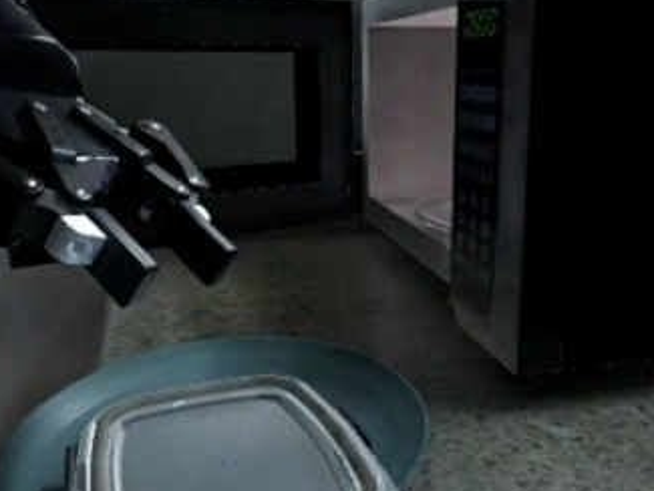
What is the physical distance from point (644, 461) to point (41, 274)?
694 mm

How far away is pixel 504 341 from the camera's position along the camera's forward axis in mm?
414

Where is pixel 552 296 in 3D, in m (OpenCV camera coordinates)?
(0.134, 0.030, 0.402)

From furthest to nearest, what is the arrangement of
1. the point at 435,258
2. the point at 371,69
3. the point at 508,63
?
the point at 371,69 > the point at 435,258 > the point at 508,63

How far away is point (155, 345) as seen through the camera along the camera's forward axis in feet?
1.77

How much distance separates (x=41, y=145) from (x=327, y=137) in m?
0.53

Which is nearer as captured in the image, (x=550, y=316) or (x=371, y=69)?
(x=550, y=316)

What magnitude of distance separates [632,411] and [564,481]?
0.10m

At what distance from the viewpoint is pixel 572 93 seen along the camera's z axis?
1.230 feet

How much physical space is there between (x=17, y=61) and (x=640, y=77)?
32.2cm

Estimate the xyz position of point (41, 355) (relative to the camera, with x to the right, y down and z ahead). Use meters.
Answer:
(-0.343, 0.132, 0.855)

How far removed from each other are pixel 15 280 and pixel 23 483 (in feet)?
1.75

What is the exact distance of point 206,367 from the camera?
0.46 metres

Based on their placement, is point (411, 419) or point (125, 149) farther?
point (411, 419)

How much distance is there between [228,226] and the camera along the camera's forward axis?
0.76 m

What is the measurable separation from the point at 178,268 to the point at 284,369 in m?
0.32

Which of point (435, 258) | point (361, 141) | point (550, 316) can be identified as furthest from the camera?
point (361, 141)

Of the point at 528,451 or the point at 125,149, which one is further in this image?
the point at 528,451

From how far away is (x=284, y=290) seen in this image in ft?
2.17

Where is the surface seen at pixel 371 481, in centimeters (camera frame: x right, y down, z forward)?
(1.9, 10.1, 29.5)

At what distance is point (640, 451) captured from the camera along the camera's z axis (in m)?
0.37

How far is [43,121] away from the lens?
299 millimetres

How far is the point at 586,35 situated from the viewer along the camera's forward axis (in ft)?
1.21
